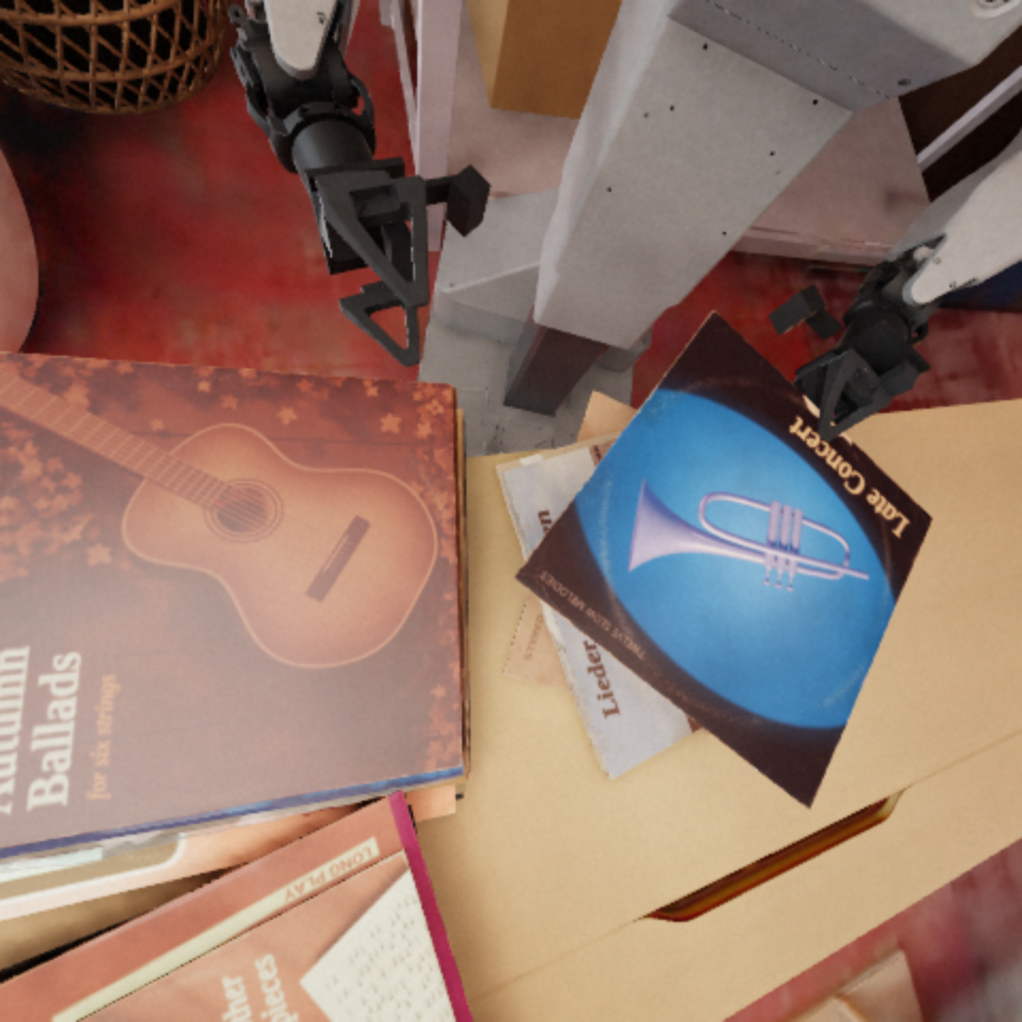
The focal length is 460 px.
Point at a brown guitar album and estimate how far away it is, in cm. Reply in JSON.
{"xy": [141, 665], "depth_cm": 30.7}
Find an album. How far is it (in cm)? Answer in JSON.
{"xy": [169, 829], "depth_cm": 30.3}
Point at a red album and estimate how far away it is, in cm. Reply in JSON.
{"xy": [86, 986], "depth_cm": 27.2}
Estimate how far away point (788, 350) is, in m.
1.649
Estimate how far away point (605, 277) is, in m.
0.577
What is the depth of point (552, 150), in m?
1.253
